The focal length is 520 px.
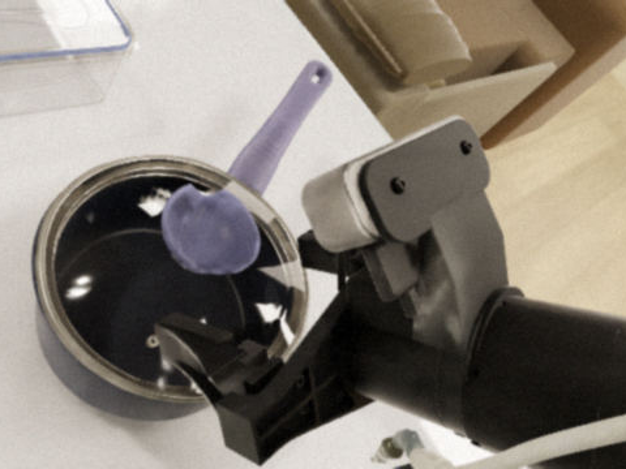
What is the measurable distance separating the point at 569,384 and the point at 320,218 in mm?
89

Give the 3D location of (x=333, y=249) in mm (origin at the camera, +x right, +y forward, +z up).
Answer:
(6, 167, -5)

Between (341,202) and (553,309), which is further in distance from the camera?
(553,309)

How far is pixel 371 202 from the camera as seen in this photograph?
0.151 m

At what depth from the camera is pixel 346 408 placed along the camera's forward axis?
0.716 feet

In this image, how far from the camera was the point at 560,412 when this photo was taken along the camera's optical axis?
159 millimetres

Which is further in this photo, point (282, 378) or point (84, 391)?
point (84, 391)

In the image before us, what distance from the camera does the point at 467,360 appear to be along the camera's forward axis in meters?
0.176

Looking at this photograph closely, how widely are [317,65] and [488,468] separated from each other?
1.322 ft

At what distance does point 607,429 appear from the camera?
0.332 feet

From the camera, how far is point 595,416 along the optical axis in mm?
153

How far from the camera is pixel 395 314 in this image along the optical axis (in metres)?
0.190

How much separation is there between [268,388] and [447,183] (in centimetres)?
9.5

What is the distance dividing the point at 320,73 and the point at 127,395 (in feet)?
1.038

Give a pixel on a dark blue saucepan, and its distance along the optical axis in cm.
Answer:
(121, 404), 30.7 cm

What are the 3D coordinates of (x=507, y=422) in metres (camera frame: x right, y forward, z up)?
(0.062, 0.169, -0.060)

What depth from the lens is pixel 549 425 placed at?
0.161m

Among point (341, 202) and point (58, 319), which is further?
point (58, 319)
